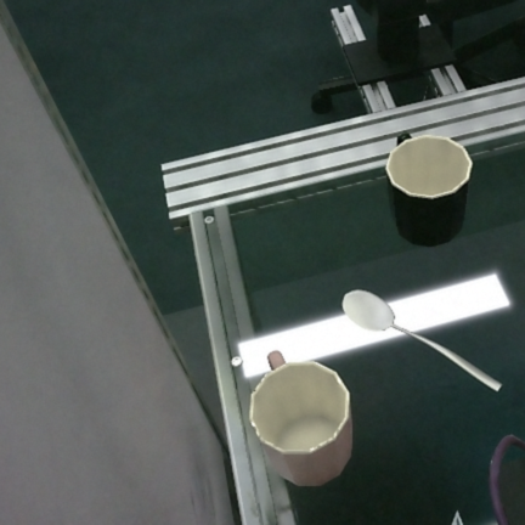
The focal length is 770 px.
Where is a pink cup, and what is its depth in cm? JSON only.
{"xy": [305, 411], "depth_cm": 68.9}
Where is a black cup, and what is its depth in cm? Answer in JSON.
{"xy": [434, 201], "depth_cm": 72.9}
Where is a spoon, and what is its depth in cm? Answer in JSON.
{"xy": [359, 311], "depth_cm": 75.7}
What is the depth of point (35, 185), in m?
0.380
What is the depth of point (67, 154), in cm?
46.3
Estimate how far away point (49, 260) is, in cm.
37.0
